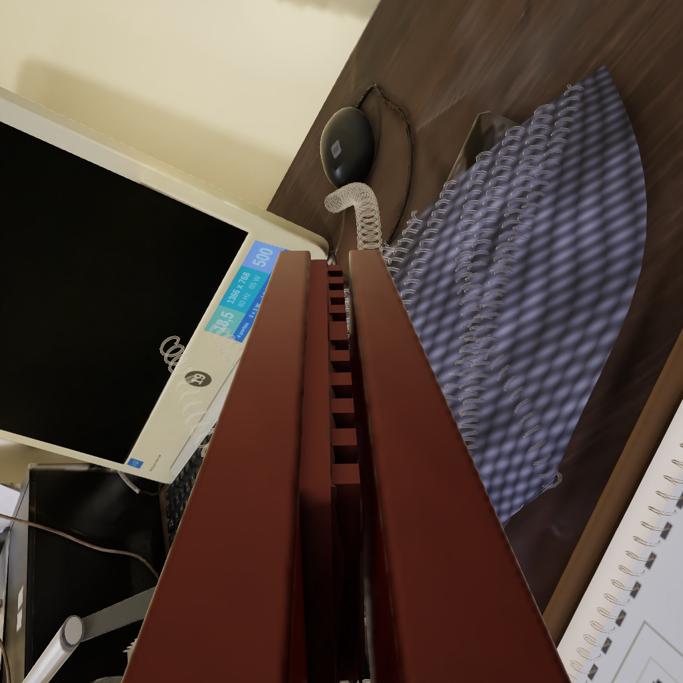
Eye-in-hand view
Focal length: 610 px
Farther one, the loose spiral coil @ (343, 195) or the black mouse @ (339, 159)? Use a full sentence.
Seen from the camera, of the loose spiral coil @ (343, 195) and the black mouse @ (339, 159) the further one is the black mouse.
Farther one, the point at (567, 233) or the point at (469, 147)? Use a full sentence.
Seen from the camera, of the point at (567, 233) and the point at (469, 147) the further one is the point at (469, 147).
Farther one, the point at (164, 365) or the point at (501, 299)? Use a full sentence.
Seen from the camera, of the point at (164, 365) and the point at (501, 299) the further one is the point at (164, 365).
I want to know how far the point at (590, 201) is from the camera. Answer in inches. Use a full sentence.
The depth at the point at (590, 201) is 11.2 inches.
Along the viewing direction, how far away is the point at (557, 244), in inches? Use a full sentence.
Along the camera's viewing axis, the point at (557, 244) is 11.2 inches out.
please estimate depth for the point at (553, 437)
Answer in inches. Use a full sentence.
From where the picture was taken, the point at (553, 437) is about 10.3 inches away.
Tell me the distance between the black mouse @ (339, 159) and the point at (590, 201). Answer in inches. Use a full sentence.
A straight line from the black mouse @ (339, 159) to the point at (590, 201) would be 11.0 inches long.
